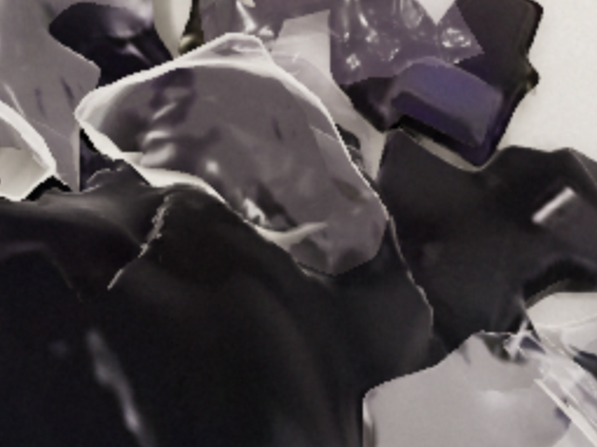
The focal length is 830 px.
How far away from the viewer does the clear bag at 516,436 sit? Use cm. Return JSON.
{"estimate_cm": 29.6}

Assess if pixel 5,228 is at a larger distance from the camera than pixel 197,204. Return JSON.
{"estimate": false}

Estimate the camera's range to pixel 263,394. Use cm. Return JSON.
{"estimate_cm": 22.6}

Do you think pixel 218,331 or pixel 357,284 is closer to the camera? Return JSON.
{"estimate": "pixel 218,331"}

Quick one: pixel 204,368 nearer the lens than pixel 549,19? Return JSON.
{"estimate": true}

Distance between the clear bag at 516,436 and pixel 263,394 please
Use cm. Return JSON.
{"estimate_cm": 11.5}

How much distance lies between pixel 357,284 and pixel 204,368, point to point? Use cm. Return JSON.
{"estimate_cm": 8.3}

